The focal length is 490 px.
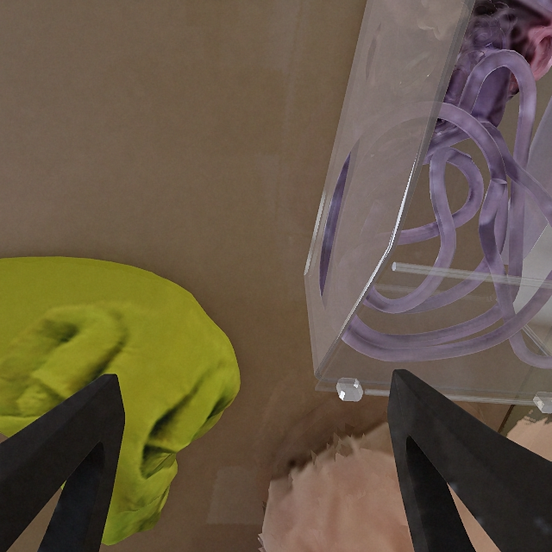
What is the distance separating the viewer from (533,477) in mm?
64

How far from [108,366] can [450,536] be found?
0.594 feet

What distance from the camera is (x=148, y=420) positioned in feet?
0.793

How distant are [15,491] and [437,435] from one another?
6.5 centimetres

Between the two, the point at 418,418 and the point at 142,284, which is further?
the point at 142,284

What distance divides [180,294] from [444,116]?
0.142 metres

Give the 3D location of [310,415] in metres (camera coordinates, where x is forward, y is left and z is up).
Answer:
(0.297, -0.021, -0.084)

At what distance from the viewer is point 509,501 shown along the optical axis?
61mm

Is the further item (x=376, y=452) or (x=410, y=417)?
(x=376, y=452)

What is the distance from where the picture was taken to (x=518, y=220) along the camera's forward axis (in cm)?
20.4

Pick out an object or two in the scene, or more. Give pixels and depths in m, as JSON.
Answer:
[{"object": "pink hair ring", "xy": [536, 39], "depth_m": 0.188}, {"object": "purple coiled cord", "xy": [437, 153], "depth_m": 0.184}]

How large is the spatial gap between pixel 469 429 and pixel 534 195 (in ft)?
0.470

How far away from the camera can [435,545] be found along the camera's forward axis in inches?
3.52

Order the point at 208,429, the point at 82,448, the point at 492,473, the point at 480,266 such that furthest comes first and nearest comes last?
the point at 208,429 → the point at 480,266 → the point at 82,448 → the point at 492,473

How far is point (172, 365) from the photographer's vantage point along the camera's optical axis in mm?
230

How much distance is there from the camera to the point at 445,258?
0.187 metres

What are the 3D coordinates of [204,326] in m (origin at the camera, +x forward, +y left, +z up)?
(0.250, 0.036, -0.026)

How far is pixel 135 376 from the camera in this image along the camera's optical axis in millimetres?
234
